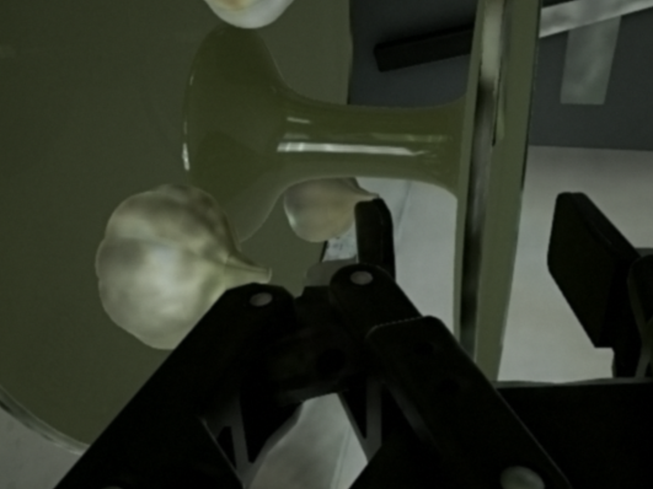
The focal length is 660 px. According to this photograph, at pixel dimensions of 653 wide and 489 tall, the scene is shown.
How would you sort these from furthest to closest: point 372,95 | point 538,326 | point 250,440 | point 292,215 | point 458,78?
1. point 372,95
2. point 458,78
3. point 538,326
4. point 292,215
5. point 250,440

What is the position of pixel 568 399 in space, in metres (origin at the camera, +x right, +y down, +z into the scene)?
(0.035, 0.023, 0.095)

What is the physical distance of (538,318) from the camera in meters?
0.571

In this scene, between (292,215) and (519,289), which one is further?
(519,289)

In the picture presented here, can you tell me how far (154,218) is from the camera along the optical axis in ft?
0.608

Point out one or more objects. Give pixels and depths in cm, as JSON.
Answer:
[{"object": "green glass cake stand", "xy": [269, 144], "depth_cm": 25.5}]

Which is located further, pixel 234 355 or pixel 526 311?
pixel 526 311

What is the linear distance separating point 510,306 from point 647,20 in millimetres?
257

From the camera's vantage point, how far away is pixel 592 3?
0.529 meters

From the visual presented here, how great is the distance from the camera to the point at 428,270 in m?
0.624

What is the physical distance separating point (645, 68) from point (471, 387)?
575 mm

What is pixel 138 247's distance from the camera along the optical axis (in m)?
0.182

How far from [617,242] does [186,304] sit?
113 mm

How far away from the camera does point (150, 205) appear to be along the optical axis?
0.613 ft

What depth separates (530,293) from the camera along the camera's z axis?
0.588m

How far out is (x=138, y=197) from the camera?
190 millimetres

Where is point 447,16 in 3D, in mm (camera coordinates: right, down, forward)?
(105, -198, 587)

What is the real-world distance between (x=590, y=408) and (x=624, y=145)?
0.618m
